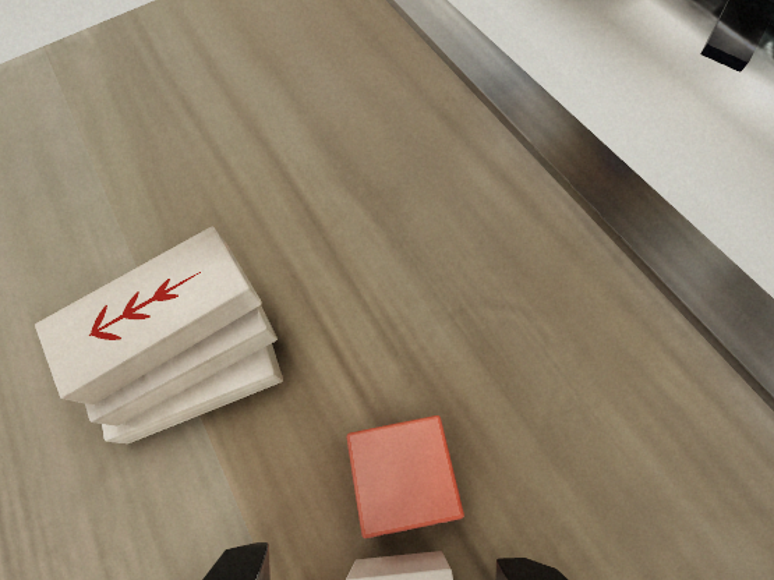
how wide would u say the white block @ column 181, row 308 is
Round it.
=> ~3 centimetres.
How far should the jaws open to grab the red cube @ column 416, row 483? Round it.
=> ~3 centimetres.
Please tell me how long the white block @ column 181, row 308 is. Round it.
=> ~6 centimetres.
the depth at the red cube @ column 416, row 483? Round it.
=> ~12 centimetres.
